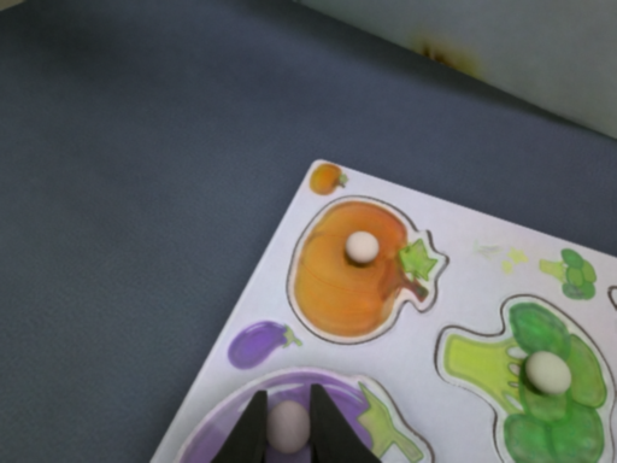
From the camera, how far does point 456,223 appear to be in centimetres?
16.4

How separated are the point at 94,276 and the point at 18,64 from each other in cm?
17.4

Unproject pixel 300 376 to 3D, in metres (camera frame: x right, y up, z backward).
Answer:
(-0.003, -0.048, -0.117)

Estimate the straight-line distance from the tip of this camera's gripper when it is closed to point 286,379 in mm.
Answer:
12

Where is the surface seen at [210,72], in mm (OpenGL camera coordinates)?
(-64, 103, -232)

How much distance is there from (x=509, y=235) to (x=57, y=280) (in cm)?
19.7

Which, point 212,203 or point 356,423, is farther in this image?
point 212,203

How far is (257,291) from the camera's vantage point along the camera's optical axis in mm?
143

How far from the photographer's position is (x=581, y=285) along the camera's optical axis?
0.492 feet

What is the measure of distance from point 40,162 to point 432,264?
20.0cm

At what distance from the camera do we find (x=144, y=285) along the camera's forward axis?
5.89 inches

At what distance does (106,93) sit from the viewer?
0.215 m

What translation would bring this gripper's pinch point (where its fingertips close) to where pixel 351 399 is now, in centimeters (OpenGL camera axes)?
(2.0, -0.3, -0.9)

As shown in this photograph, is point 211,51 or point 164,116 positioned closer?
point 164,116

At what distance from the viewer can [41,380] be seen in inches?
5.03

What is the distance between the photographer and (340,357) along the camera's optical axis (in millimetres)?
130

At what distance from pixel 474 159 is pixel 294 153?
0.332 ft

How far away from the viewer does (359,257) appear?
0.470ft

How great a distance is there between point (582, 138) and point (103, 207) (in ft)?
0.891

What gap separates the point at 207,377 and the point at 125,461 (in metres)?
0.035

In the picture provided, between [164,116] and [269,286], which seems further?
[164,116]

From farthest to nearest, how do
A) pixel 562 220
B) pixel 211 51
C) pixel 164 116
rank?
pixel 211 51 > pixel 164 116 > pixel 562 220

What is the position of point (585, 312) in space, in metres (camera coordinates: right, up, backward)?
(0.112, -0.033, -0.144)

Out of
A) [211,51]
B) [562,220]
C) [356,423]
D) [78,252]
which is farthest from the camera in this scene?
[211,51]

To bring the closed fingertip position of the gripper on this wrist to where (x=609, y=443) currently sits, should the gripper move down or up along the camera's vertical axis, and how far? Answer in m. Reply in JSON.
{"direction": "down", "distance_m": 0.019}

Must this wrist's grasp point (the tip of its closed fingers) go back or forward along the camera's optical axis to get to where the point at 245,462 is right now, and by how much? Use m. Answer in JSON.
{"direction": "back", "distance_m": 0.038}

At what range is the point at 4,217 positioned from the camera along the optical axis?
0.164 meters
